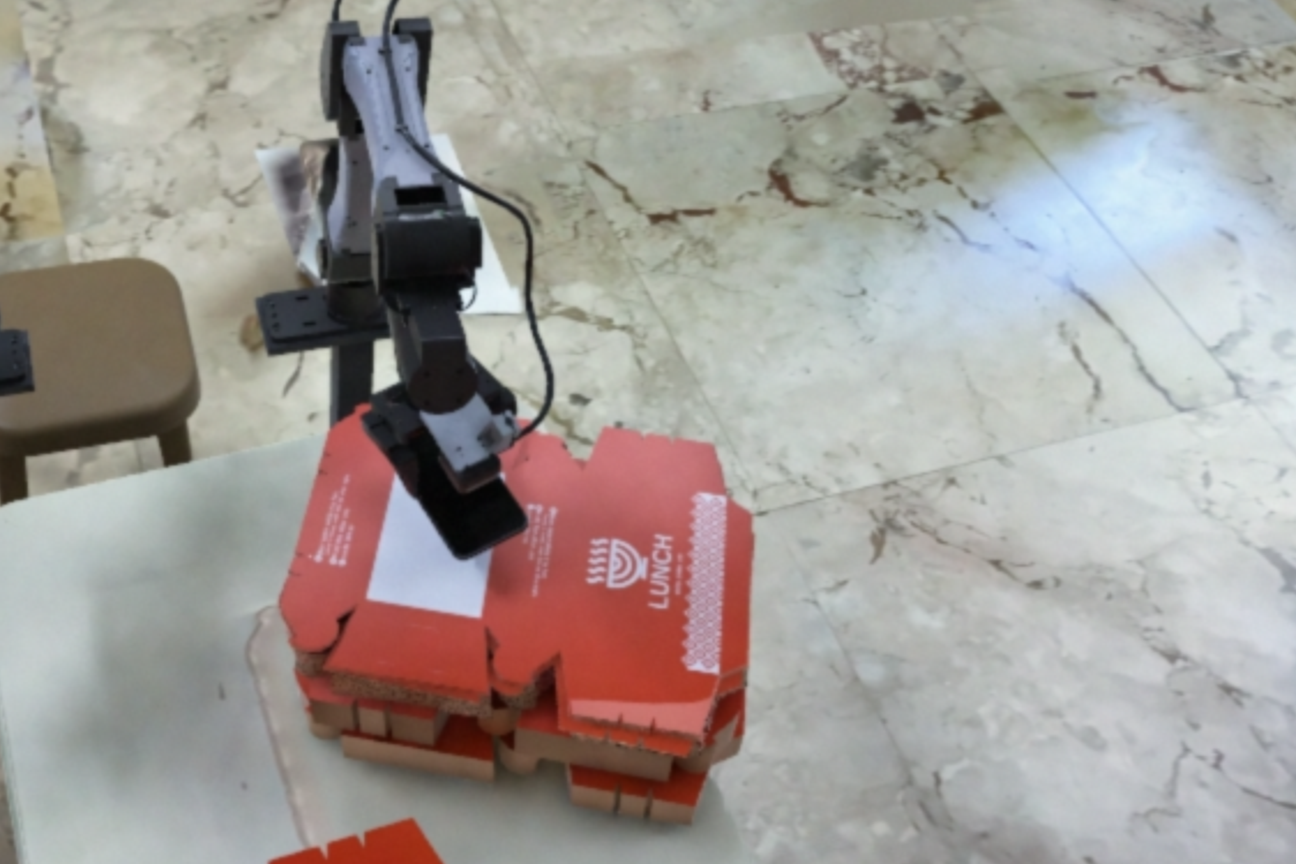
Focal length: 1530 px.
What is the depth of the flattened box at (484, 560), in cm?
138.5
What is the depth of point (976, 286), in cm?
295.4
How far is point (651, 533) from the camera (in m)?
1.424
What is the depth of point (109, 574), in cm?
147.9
